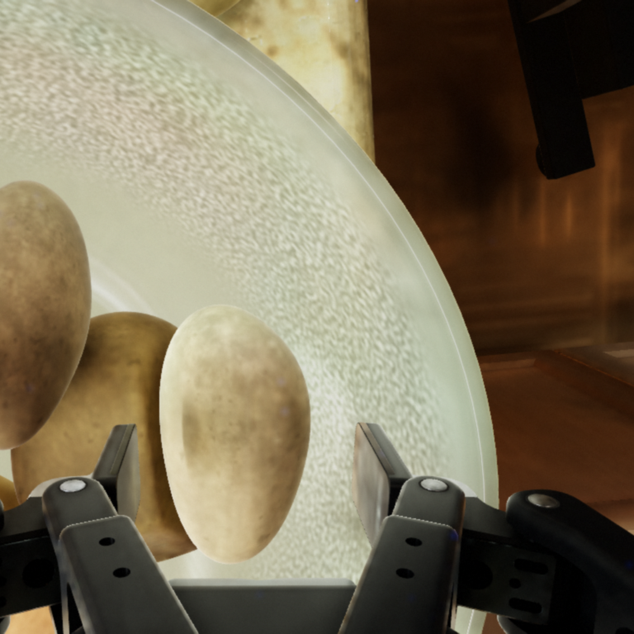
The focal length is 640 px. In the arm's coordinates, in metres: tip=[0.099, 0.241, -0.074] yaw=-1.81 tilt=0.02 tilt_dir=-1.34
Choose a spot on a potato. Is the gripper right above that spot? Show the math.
Potato: pixel (207, 426)
Where the gripper would land: (244, 443)
Offset right in the image ≈ -0.010 m
Offset up in the image ≈ 0.005 m
Image right, in the arm's axes = (cos(yaw), sin(yaw)) = (cos(-1.81), sin(-1.81)) = (-0.237, -0.972)
Image up, in the arm's axes = (-sin(yaw), cos(yaw)) = (0.972, -0.237)
Move = offset right · image right + offset up · image up = -0.010 · (-0.237, -0.972) + 0.005 · (0.972, -0.237) = (0.007, 0.009) m
New position = tip + move = (0.099, 0.241) + (0.007, 0.009) = (0.106, 0.250) m
Distance to move = √(0.007² + 0.009²) = 0.011 m
Lined up (within 0.02 m)? 0.011 < 0.02, so yes
